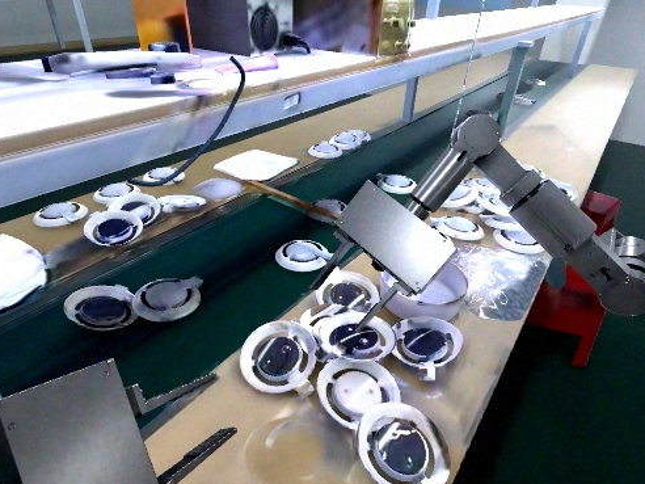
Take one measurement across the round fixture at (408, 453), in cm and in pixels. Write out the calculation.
True size ≈ 13.6 cm
Edges: (358, 425), (448, 475)
Size in pixels = √((448 - 358)² + (475 - 425)²) = 103 px
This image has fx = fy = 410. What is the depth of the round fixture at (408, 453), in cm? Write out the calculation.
Depth = focal length × true size / size in pixels = 410 × 13.6 / 103 = 54.1 cm
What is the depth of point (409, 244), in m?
0.581
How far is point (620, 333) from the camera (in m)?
1.921
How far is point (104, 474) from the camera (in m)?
0.295
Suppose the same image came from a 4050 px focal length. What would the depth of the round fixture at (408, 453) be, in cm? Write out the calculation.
Depth = focal length × true size / size in pixels = 4050 × 13.6 / 103 = 534.8 cm
